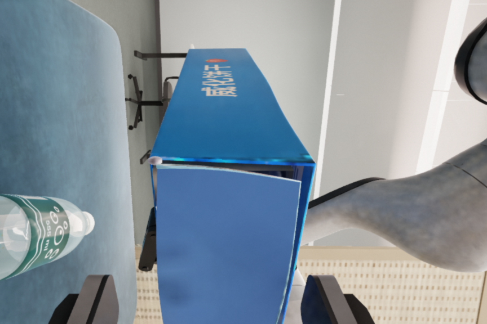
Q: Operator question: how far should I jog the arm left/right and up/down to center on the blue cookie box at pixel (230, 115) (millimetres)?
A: Roughly 9 millimetres right and 44 millimetres up.
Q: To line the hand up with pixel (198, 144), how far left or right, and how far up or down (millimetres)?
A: Roughly 4 millimetres left and 44 millimetres up.
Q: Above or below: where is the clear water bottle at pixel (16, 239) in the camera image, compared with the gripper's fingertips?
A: The clear water bottle at pixel (16, 239) appears above the gripper's fingertips in the camera image.
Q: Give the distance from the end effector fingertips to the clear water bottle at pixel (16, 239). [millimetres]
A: The fingertips are 168 millimetres from the clear water bottle at pixel (16, 239).
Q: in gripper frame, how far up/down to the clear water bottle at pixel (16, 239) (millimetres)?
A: In the end effector's frame, the vertical correction needed to align with the clear water bottle at pixel (16, 239) is 61 millimetres down.
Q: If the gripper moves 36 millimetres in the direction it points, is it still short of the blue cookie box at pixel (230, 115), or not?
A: yes
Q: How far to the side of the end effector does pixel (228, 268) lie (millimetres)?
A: Around 6 millimetres right.
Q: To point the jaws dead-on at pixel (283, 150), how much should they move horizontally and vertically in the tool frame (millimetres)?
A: Shift 22 millimetres right and 44 millimetres up.
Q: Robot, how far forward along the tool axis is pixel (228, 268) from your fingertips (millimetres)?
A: 8 millimetres from the fingertips.
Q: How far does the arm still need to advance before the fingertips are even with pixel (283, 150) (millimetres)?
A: About 18 millimetres along the axis.
